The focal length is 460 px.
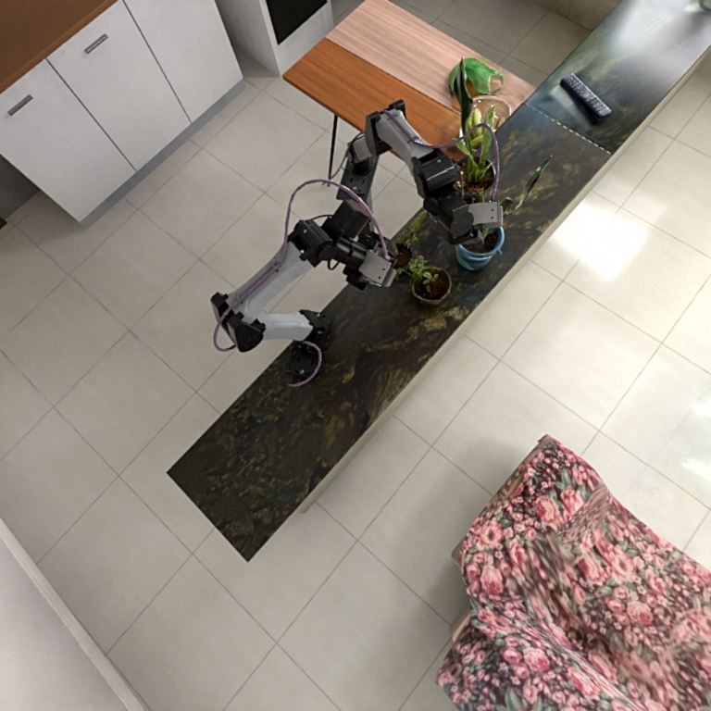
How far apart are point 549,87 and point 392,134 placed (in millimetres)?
889

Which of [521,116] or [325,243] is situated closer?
[325,243]

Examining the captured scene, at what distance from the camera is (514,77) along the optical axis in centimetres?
189.8

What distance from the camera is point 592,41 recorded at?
1621 mm

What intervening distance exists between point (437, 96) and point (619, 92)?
67.7 centimetres

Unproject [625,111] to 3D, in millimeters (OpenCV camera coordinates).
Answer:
(885, -800, 1522)

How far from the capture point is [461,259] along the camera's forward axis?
1.37 metres

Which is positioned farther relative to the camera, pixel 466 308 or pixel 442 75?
pixel 442 75

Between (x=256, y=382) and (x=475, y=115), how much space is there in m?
1.30

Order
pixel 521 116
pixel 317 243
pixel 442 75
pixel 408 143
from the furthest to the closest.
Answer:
1. pixel 442 75
2. pixel 521 116
3. pixel 408 143
4. pixel 317 243

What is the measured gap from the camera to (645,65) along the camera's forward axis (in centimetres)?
157.0

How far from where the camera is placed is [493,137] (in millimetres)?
923

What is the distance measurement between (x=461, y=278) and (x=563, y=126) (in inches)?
25.52

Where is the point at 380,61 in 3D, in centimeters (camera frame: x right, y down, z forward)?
(10.5, -126.0, 199.0)

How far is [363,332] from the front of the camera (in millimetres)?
1377

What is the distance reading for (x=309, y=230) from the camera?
36.21 inches

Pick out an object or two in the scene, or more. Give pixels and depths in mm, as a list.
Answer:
- green plastic bag (478, 71): 1884 mm
- black remote control (573, 82): 1545 mm
- small brown plant pot (433, 285): 1360 mm

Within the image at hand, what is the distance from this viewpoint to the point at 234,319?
3.026 ft
